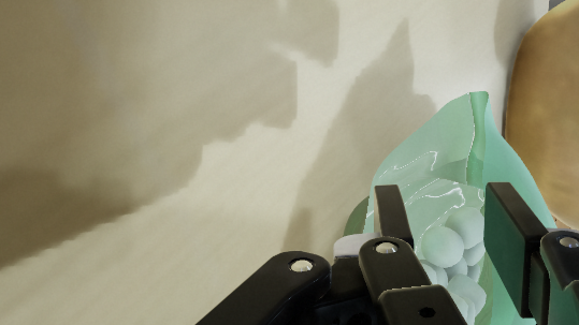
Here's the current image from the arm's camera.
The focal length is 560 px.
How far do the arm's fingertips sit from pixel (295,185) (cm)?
6 cm from the fingertips.
